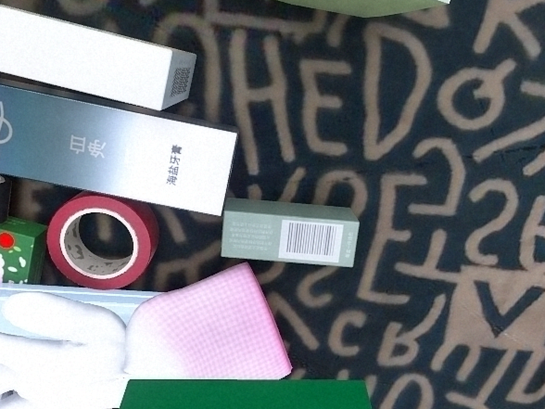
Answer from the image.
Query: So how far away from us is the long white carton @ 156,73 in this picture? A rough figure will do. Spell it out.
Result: Sixteen centimetres
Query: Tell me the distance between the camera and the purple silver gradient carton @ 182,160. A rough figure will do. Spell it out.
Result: Twenty-one centimetres
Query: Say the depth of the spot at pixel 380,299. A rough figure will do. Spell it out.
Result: Twenty-five centimetres
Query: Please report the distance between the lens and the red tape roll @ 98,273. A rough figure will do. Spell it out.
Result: Twenty-two centimetres
